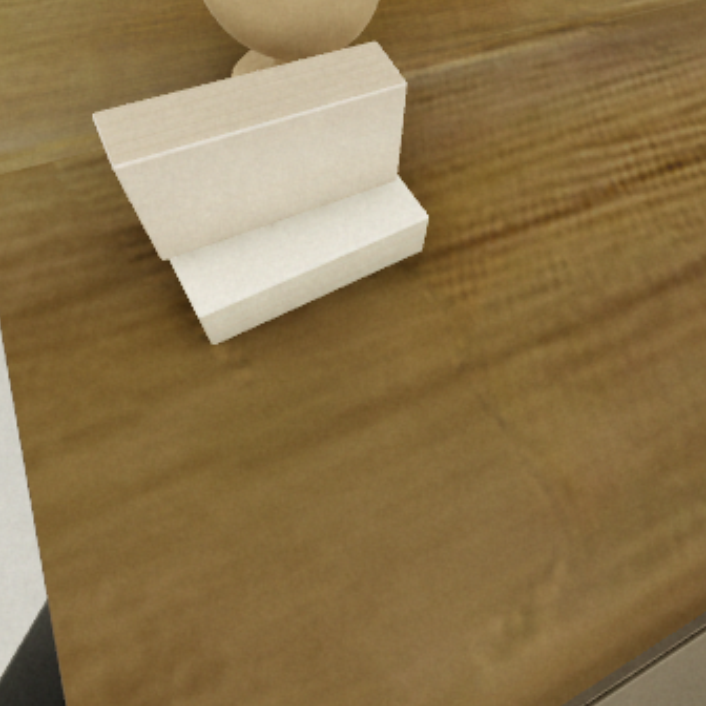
the wooden cup at pixel (263, 9) → point (572, 391) length = 115 mm
range the wooden block at pixel (293, 167) to the flat white block at pixel (320, 244) = 19 mm
the flat white block at pixel (320, 244) distance from viewpoint = 131 mm
point (572, 391) depth (from camera) = 131 mm
viewer distance to the wooden block at pixel (293, 167) = 119 mm
the wooden cup at pixel (263, 9) observed depth = 123 mm
point (80, 173) depth estimate = 158 mm
camera depth of point (585, 505) = 120 mm
